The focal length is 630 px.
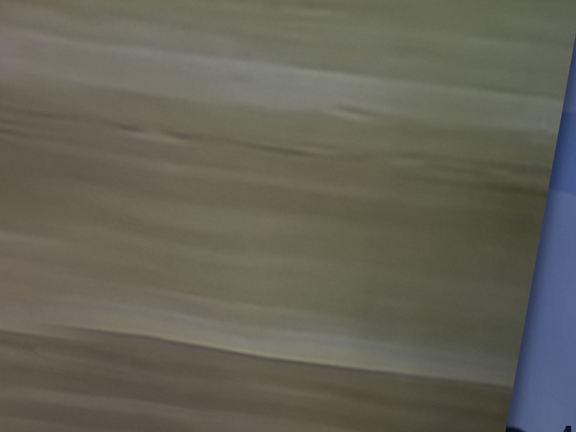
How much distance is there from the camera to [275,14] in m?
0.351

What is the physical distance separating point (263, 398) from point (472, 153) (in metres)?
0.191

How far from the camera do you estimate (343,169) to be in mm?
363

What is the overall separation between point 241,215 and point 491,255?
148mm

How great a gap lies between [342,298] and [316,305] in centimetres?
1.6

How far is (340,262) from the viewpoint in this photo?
37.0 cm

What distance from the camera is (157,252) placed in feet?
1.219

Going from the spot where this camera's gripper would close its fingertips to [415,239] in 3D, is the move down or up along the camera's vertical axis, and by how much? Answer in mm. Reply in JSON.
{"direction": "up", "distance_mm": 26}

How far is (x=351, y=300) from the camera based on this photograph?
37.4 centimetres

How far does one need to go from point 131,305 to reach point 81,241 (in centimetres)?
4.7

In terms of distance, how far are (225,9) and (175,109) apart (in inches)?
2.44

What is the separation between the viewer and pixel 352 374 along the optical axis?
38.0cm

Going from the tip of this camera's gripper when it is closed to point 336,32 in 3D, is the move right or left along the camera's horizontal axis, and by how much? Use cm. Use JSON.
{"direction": "right", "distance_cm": 3.2}

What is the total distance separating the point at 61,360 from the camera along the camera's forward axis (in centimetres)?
38.2

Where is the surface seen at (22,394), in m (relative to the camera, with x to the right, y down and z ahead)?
(-0.162, 0.109, 0.385)

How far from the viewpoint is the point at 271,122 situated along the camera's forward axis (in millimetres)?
360

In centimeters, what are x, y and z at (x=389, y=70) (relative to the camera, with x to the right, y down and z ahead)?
(5.7, -8.2, 35.4)

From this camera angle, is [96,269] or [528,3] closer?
[528,3]

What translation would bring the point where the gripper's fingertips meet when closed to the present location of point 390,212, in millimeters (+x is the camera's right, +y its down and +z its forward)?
(64, -41, 266)

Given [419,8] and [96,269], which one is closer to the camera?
[419,8]

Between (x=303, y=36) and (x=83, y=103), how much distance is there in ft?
0.428

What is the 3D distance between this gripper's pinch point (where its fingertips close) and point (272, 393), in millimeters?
291

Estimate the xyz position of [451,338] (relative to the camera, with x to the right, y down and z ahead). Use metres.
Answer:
(0.097, 0.073, 0.376)

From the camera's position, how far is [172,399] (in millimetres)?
384
